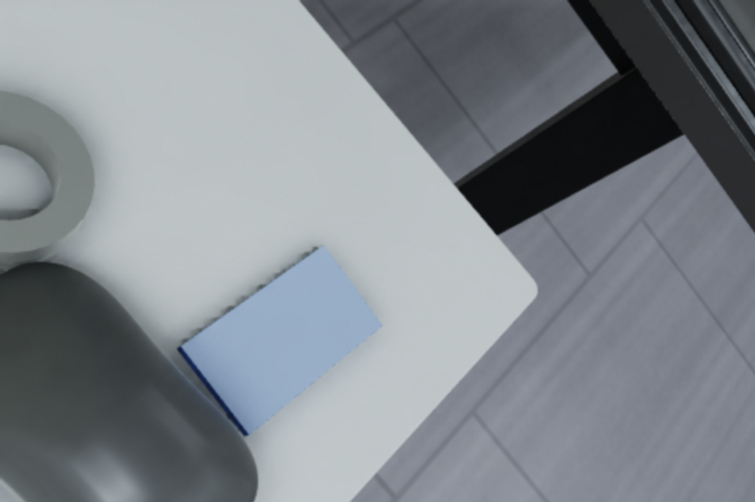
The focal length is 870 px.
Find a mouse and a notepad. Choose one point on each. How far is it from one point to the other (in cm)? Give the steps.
Mouse: pixel (74, 409), depth ≈ 24.2 cm
Notepad: pixel (318, 323), depth ≈ 31.8 cm
Difference in the image plane ≈ 6.3 cm
Depth difference = 31.8 − 24.2 = 7.6 cm
Distance = √(difference in the image plane² + depth difference²) = √(6.3² + 7.6²) = 9.9 cm
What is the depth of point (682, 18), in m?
0.442
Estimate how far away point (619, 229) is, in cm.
144.1
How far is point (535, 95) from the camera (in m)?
1.411
